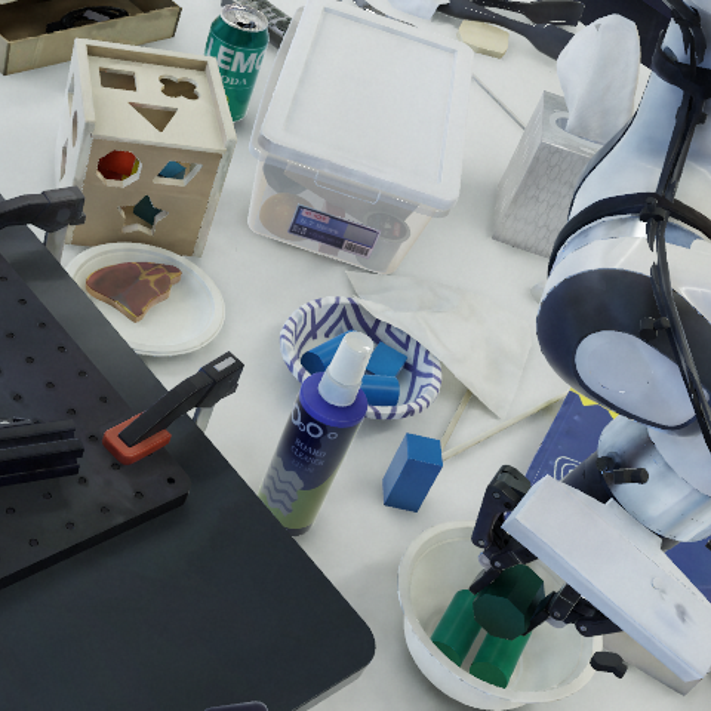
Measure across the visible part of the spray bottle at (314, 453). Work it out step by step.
Actual size ≈ 4.9 cm
Edge pixels: (280, 437), (340, 465)
Size in pixels = √((340 − 280)² + (465 − 437)²) = 66 px
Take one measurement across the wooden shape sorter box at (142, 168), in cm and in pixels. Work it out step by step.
Actual size ≈ 19.1 cm
Edge pixels: (132, 242), (159, 49)
Size in pixels = √((159 − 132)² + (242 − 49)²) = 195 px
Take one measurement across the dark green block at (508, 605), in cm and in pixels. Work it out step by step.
Actual size ≈ 5.4 cm
Edge pixels: (485, 629), (538, 576)
Size in pixels = √((538 − 485)² + (629 − 576)²) = 75 px
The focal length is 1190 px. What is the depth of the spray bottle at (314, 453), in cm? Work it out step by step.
Distance = focal length × actual size / size in pixels = 1190 × 4.9 / 66 = 88.3 cm
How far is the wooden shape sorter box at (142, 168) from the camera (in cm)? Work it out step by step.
Distance = focal length × actual size / size in pixels = 1190 × 19.1 / 195 = 116.6 cm
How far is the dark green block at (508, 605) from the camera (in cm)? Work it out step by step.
Distance = focal length × actual size / size in pixels = 1190 × 5.4 / 75 = 85.7 cm
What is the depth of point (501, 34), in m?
1.67
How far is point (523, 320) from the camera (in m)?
1.22
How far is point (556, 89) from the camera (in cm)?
161.3
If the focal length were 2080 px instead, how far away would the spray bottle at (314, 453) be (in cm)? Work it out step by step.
Distance = focal length × actual size / size in pixels = 2080 × 4.9 / 66 = 154.4 cm
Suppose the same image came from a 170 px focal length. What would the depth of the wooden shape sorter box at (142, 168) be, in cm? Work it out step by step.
Distance = focal length × actual size / size in pixels = 170 × 19.1 / 195 = 16.7 cm
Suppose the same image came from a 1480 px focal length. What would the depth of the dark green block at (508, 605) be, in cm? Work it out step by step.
Distance = focal length × actual size / size in pixels = 1480 × 5.4 / 75 = 106.6 cm
